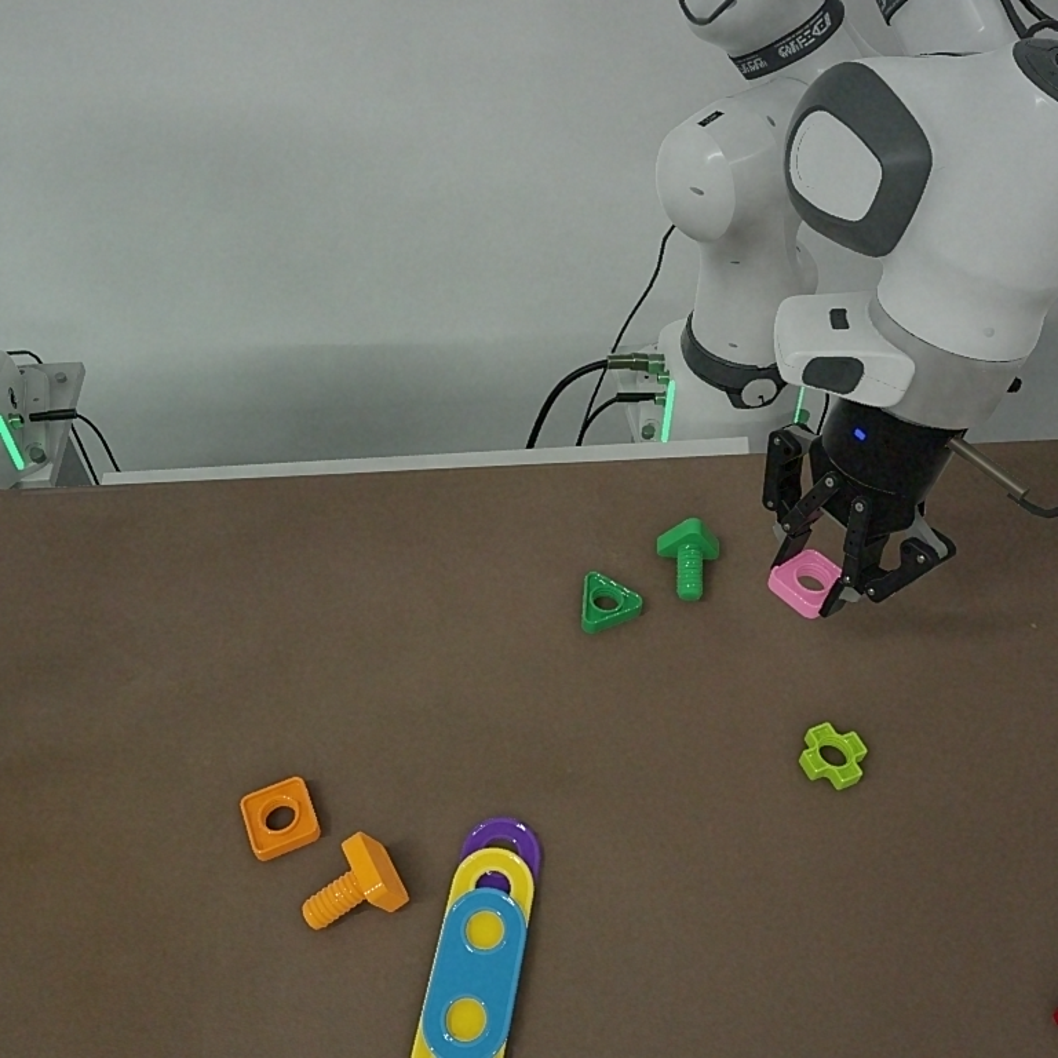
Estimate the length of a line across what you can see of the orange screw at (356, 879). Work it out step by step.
Real span ≈ 6.1 cm
Edges: (303, 906), (392, 863)
Apparent span = √((392 − 303)² + (906 − 863)²) = 99 px
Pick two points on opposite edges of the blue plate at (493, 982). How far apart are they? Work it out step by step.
Real span ≈ 5.1 cm
Edges: (434, 967), (517, 982)
Apparent span = √((517 − 434)² + (982 − 967)²) = 84 px
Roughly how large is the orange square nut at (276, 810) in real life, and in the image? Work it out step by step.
Real span ≈ 4.6 cm
Edges: (268, 786), (290, 851)
Apparent span = √((290 − 268)² + (851 − 786)²) = 69 px
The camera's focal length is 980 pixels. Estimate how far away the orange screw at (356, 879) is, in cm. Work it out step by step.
Distance from the camera = focal length × real span / apparent span = 980 × 6.1 / 99 = 60.4 cm
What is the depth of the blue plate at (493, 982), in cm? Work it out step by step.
Distance from the camera = focal length × real span / apparent span = 980 × 5.1 / 84 = 59.5 cm
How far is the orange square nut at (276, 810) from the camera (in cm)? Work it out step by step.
Distance from the camera = focal length × real span / apparent span = 980 × 4.6 / 69 = 65.3 cm
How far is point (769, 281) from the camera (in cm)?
86.0
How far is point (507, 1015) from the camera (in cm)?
57.4
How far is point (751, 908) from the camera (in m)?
0.630
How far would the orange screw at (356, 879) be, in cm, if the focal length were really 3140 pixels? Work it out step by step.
Distance from the camera = focal length × real span / apparent span = 3140 × 6.1 / 99 = 193.5 cm
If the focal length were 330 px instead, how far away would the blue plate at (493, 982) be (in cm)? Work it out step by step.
Distance from the camera = focal length × real span / apparent span = 330 × 5.1 / 84 = 20.0 cm
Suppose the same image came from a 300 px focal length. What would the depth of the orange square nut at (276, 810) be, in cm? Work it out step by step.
Distance from the camera = focal length × real span / apparent span = 300 × 4.6 / 69 = 20.0 cm
